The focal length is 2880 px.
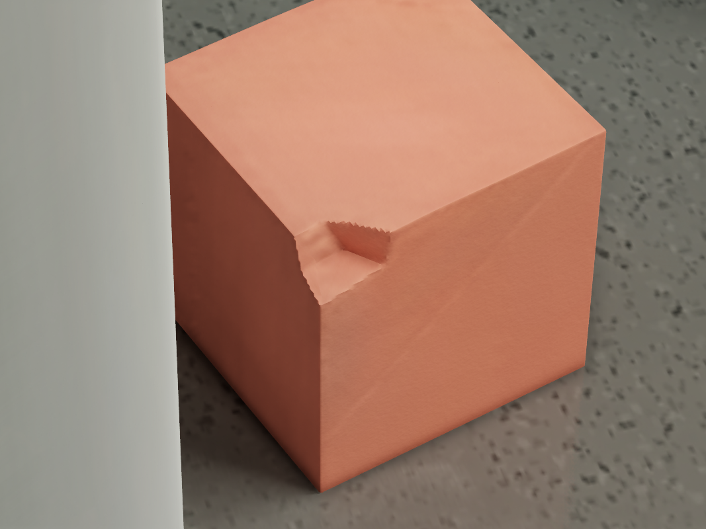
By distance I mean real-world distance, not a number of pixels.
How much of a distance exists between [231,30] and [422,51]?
10.1 cm

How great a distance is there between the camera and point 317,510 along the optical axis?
512 millimetres

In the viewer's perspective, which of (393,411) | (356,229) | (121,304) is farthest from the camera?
(393,411)

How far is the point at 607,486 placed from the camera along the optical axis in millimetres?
516

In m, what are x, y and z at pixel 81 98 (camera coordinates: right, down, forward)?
(-0.023, -0.014, 0.245)

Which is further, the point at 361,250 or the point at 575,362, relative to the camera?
the point at 575,362

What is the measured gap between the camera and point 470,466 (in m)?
0.52

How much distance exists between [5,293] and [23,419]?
1.7 centimetres

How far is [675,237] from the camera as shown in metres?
0.56

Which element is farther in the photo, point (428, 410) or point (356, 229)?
point (428, 410)

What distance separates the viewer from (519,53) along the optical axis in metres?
0.51

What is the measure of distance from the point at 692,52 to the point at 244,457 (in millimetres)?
143

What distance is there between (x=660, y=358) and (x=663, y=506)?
1.42 inches

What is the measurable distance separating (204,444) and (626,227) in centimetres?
9.9

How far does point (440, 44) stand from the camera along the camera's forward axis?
1.672 feet

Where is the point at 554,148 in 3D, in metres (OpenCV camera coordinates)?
(0.034, -0.020, 0.490)

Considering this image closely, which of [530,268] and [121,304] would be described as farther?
[530,268]

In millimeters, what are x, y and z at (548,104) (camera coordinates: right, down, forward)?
(34, -28, 498)

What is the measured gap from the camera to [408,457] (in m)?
0.52

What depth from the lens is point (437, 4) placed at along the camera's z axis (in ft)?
1.70

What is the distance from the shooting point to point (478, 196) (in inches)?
19.06

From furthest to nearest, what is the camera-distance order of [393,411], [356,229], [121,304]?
1. [393,411]
2. [356,229]
3. [121,304]

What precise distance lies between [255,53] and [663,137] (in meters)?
0.11
